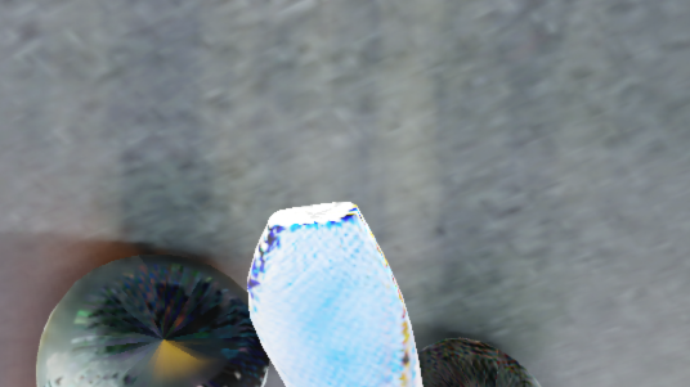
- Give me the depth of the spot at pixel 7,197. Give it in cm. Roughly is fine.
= 13
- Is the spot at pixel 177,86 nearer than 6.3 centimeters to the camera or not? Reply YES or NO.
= NO
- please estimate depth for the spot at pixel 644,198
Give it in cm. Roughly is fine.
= 14
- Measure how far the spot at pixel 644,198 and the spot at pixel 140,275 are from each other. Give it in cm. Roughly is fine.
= 5
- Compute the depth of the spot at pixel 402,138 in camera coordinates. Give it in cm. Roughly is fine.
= 13
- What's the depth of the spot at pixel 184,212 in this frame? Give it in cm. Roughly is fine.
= 14
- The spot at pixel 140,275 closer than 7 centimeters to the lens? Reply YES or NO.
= NO
